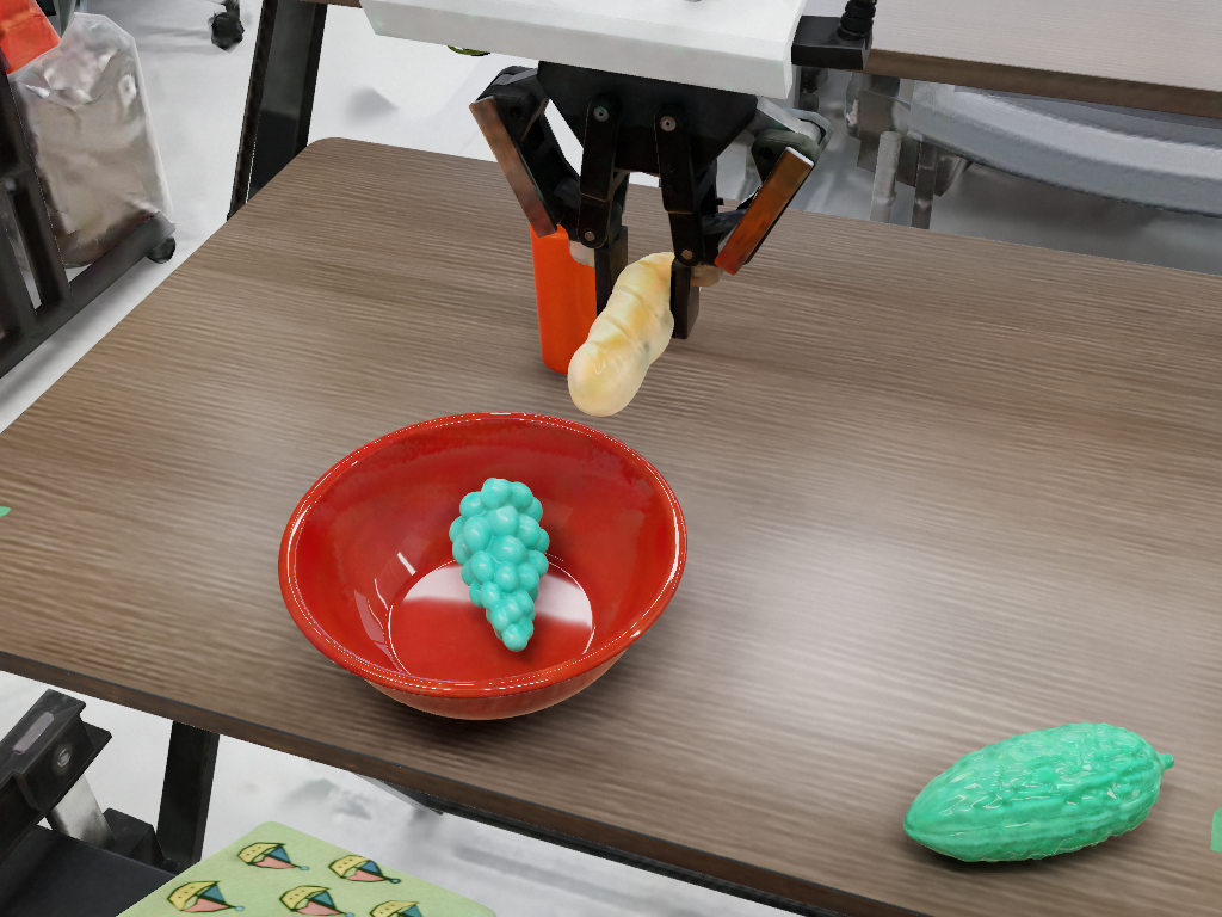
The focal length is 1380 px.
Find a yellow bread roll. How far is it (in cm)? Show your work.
Position in the image: (619, 343)
Opposite edges: (599, 315), (662, 352)
Size in the image = sqrt((662 - 599)^2 + (352 - 315)^2) = 73 px
True size ≈ 2.9 cm
Depth = focal length * true size / size in the image = 1380 * 2.9 / 73 = 54.8 cm
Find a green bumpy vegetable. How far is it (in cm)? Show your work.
Position in the image: (1091, 769)
Opposite edges: (903, 827), (1174, 762)
Size in the image = sqrt((1174 - 903)^2 + (827 - 762)^2) = 279 px
True size ≈ 10.2 cm
Depth = focal length * true size / size in the image = 1380 * 10.2 / 279 = 50.5 cm
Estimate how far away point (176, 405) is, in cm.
69.9
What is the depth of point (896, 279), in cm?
77.6
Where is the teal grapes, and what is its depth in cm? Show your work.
Position in the image: (518, 547)
Opposite edges: (485, 480), (524, 648)
Size in the image = sqrt((524 - 485)^2 + (648 - 480)^2) = 172 px
True size ≈ 7.1 cm
Depth = focal length * true size / size in the image = 1380 * 7.1 / 172 = 57.0 cm
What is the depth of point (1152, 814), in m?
0.51
